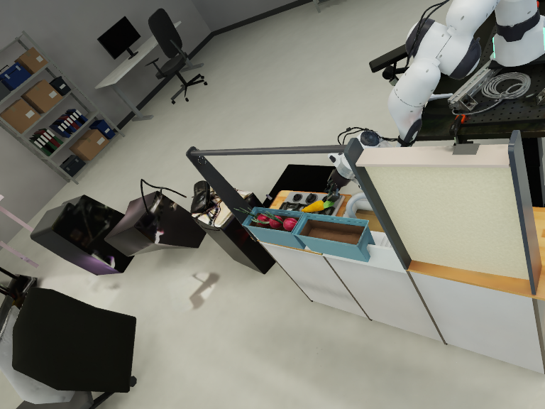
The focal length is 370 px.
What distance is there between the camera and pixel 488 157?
2.351ft

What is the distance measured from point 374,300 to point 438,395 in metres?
0.413

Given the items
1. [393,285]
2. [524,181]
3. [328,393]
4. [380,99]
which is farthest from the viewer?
[380,99]

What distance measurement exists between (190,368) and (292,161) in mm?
1649

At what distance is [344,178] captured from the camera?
139.5 cm

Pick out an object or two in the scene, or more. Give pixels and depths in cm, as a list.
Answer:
- teal planter box (332, 236): 128.7 cm
- toy carrot (319, 207): 148.8 cm

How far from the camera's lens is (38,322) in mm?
1833

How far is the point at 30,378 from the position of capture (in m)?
1.833

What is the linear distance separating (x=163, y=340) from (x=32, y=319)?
2.596 ft

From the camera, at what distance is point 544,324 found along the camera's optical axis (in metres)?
1.103

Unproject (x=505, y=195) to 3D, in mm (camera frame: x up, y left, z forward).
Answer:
(19, -489, 782)

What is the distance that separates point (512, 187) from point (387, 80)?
2.520 m

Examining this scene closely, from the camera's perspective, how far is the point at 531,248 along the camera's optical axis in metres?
0.850

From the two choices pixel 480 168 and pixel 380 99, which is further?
pixel 380 99

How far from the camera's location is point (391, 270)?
1247mm

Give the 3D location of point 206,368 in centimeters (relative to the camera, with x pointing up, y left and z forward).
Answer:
(-90.3, 36.5, 205.1)

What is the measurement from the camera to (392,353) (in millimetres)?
1602

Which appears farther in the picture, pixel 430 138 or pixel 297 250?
pixel 297 250
